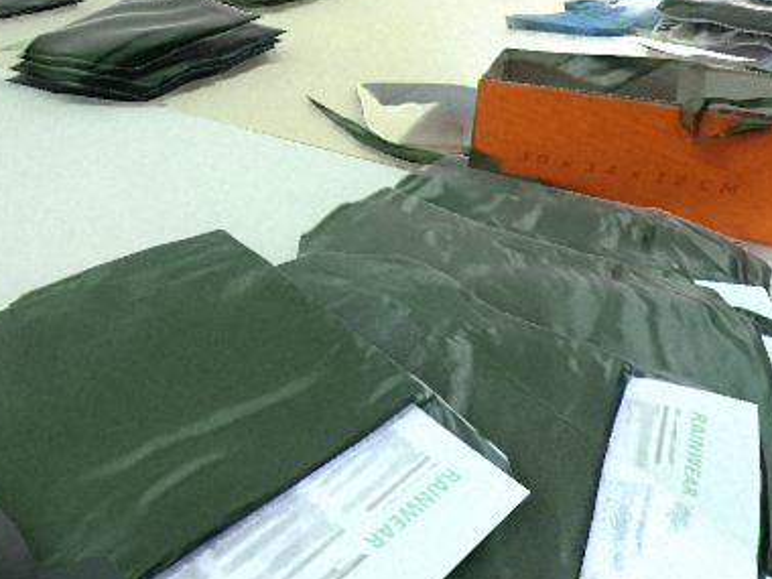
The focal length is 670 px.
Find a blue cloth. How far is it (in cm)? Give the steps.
Pixel: (590, 15)
Opposite edges: (505, 18), (629, 18)
Span in the image = 629 - 505 = 124 px
True span: about 24.0 cm
Depth = focal length * true span / span in the image = 670 * 24.0 / 124 = 129.7 cm
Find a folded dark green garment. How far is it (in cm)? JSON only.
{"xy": [124, 37], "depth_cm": 91.4}
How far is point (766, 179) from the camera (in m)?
0.59
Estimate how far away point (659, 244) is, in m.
0.56
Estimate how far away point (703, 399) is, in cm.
38.8
